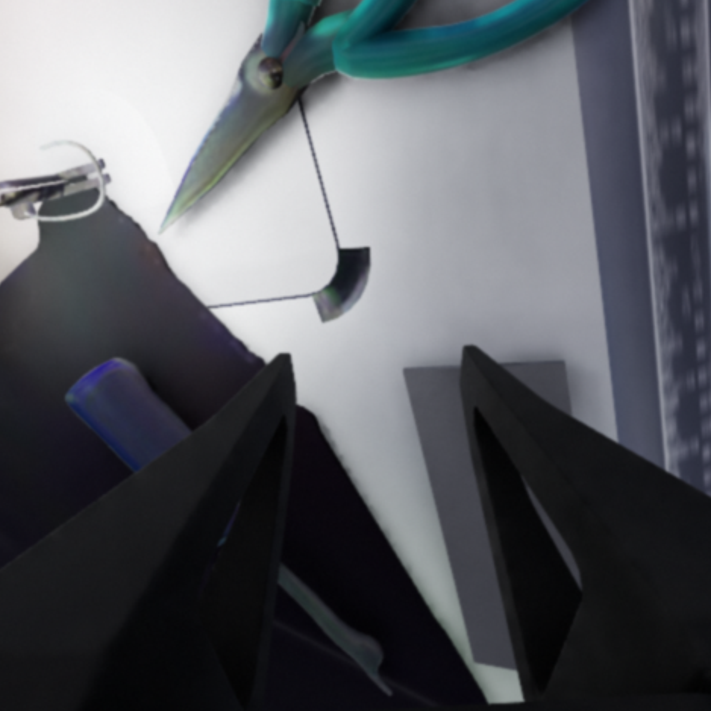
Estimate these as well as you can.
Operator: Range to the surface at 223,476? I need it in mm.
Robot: approximately 70 mm
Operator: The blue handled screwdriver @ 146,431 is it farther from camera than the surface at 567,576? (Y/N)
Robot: Y
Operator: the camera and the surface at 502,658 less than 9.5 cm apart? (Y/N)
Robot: N
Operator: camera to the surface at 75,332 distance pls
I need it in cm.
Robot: approximately 21.4 cm
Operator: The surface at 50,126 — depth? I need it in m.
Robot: approximately 0.168 m
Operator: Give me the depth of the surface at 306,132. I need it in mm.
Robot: approximately 135 mm
